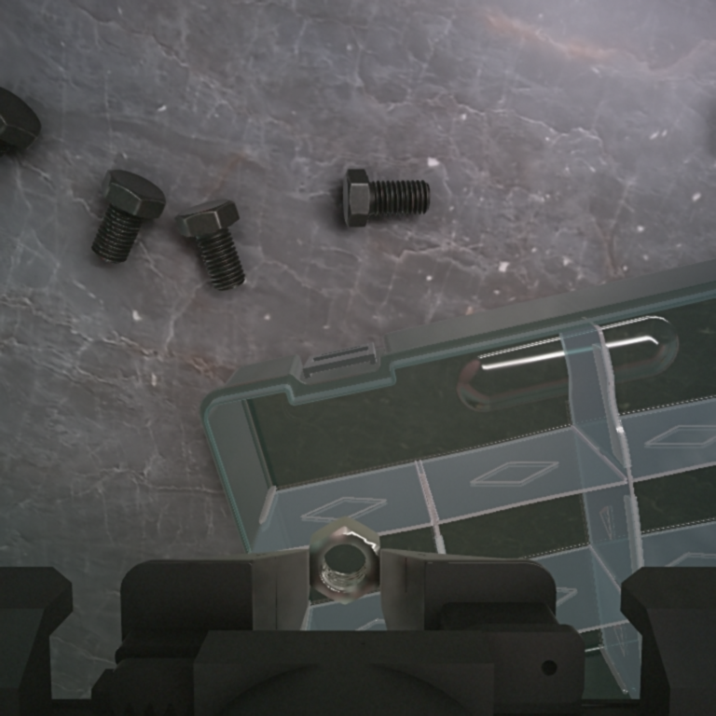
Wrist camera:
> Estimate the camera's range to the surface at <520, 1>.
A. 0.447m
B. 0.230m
B. 0.230m
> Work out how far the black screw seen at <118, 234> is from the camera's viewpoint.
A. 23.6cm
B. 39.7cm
A. 23.6cm
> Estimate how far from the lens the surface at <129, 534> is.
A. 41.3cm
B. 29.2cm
B. 29.2cm
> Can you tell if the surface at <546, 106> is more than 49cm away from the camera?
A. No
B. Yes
A. No
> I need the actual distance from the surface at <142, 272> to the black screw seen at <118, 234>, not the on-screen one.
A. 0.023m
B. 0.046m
A. 0.023m
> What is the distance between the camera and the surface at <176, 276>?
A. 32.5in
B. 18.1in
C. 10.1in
C. 10.1in
